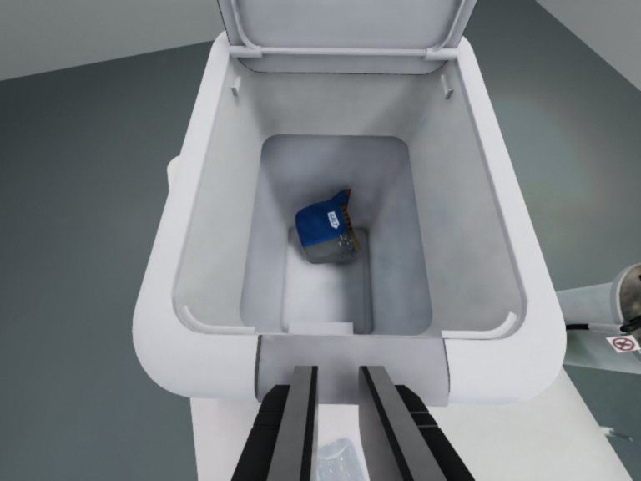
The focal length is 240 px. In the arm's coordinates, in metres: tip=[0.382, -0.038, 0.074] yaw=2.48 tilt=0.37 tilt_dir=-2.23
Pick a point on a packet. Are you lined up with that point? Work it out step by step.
Packet: at (341, 245)
Where the gripper would land: (334, 391)
Offset right in the image ~ 0.030 m
Offset up in the image ~ 0.155 m
Image right, in the arm's axes = (cos(yaw), sin(yaw)) = (cos(2.48), sin(2.48)) = (-0.789, 0.614)
Image up, in the arm's axes = (-sin(yaw), cos(yaw)) = (-0.614, -0.789)
Move = offset right * image right + offset up * image up = 0.030 * (-0.789, 0.614) + 0.155 * (-0.614, -0.789) = (-0.119, -0.104) m
Target = tip + move = (0.382, -0.038) + (-0.119, -0.104) = (0.263, -0.142) m
Distance to move = sqrt((-0.119)**2 + (-0.104)**2) = 0.158 m
Lined up (within 0.02 m)? 0.158 >= 0.02, so no
